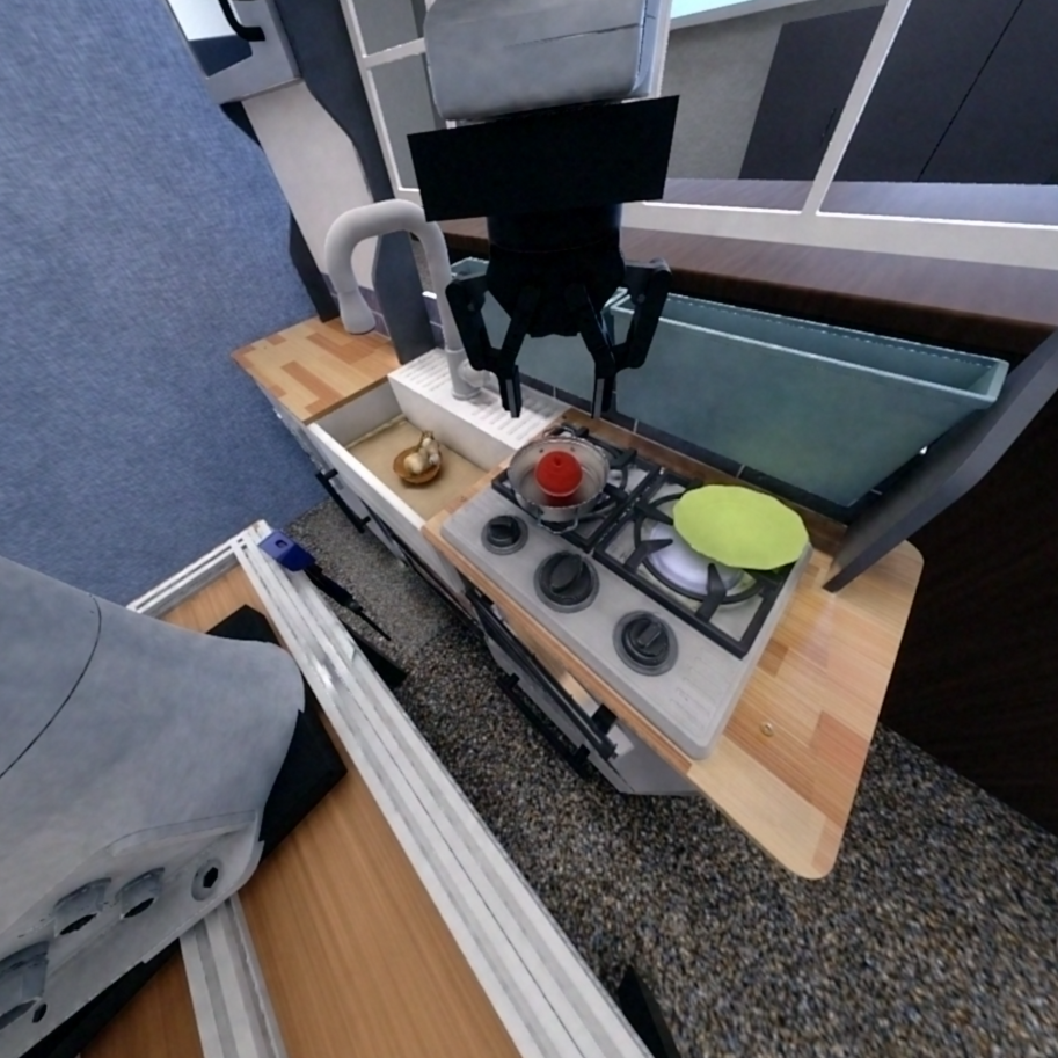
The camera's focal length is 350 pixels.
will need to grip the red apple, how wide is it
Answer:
0.045 metres
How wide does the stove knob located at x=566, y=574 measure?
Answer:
0.047 metres
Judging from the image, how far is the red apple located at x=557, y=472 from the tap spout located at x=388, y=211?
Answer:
0.322 metres
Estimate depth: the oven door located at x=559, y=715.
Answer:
0.560 metres
